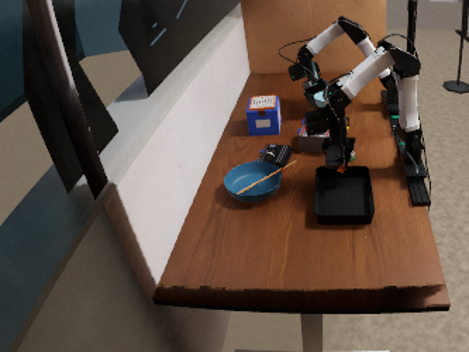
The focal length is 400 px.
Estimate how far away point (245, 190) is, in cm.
138.1
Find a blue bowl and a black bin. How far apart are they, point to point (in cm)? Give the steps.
Blue bowl: at (272, 185), depth ≈ 139.1 cm
Black bin: at (334, 204), depth ≈ 126.4 cm
Gap in the image plane ≈ 20.6 cm
Depth gap = 139.1 - 126.4 = 12.7 cm
Distance = sqrt(gap in the image plane^2 + depth gap^2) = sqrt(20.6^2 + 12.7^2) = 24.2 cm
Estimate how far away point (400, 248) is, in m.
1.077
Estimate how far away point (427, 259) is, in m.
1.027
